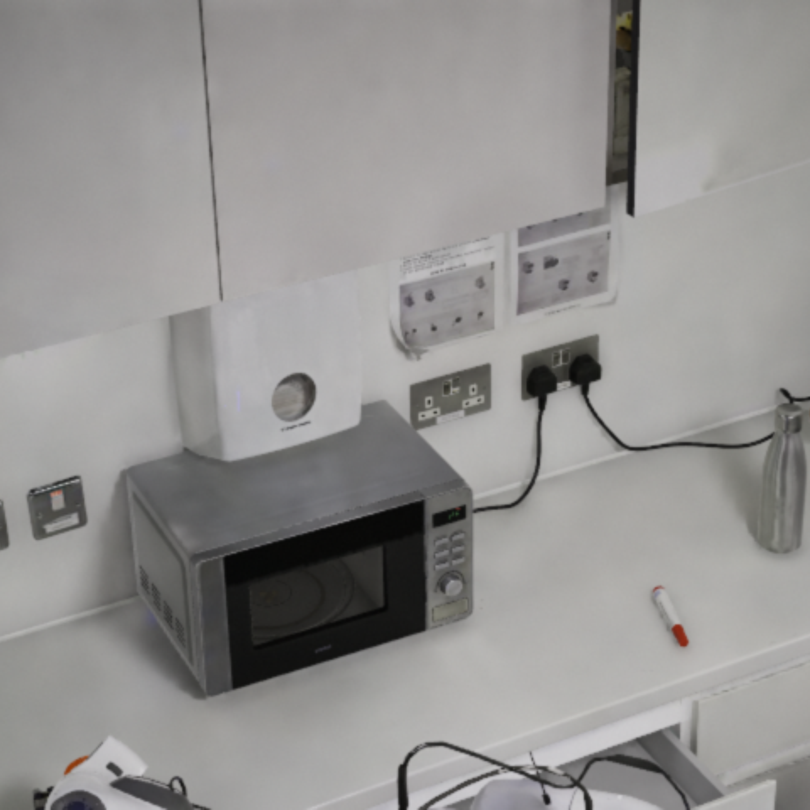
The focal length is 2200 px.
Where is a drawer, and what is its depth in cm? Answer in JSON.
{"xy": [761, 724], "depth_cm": 335.4}
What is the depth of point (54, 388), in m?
3.204
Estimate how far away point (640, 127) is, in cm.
302.4
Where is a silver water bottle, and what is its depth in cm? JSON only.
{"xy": [792, 481], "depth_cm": 341.9}
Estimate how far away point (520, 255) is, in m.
3.472
